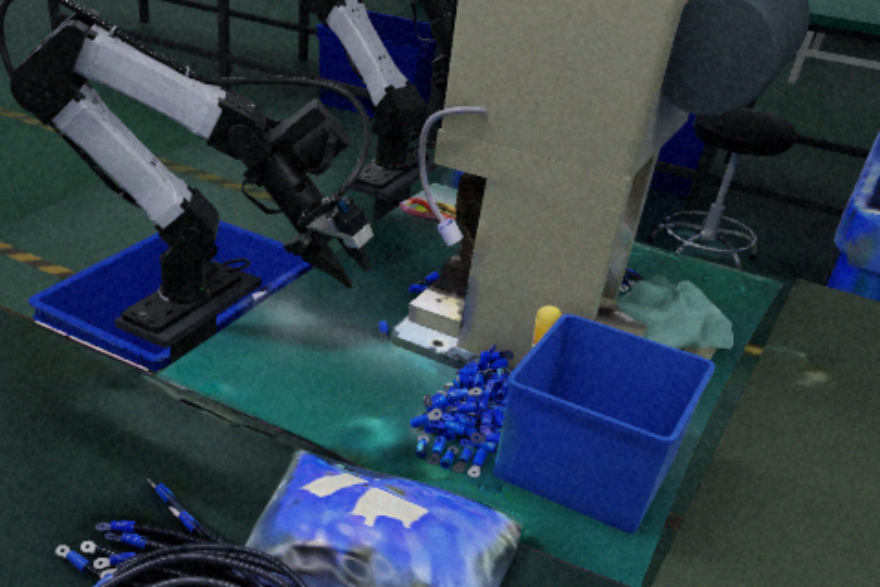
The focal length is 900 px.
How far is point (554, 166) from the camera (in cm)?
102.6
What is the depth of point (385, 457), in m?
1.061
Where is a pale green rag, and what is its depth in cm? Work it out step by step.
Location: (682, 327)
Edges: (638, 280), (706, 348)
Apparent size = √((706 − 638)² + (348 − 280)²) = 96 px
True size ≈ 13.3 cm
Depth = focal length × true size / apparent size = 900 × 13.3 / 96 = 124.7 cm
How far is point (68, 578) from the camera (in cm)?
89.2
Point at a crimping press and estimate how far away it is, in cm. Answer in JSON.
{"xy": [611, 41], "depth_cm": 92.6}
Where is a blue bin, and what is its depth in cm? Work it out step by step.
Location: (640, 402)
Edges: (508, 378), (678, 450)
Apparent size = √((678 − 508)² + (450 − 378)²) = 185 px
True size ≈ 20.3 cm
Depth = focal length × true size / apparent size = 900 × 20.3 / 185 = 98.8 cm
